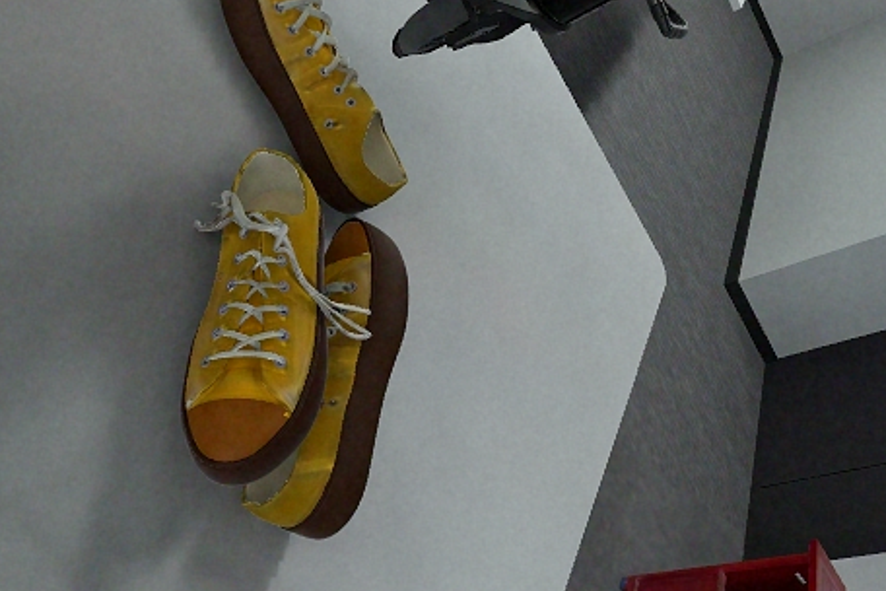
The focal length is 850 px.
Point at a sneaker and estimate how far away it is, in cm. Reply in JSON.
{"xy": [288, 10], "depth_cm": 67.5}
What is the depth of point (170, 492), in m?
0.524
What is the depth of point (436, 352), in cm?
78.4
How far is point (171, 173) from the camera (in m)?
0.595
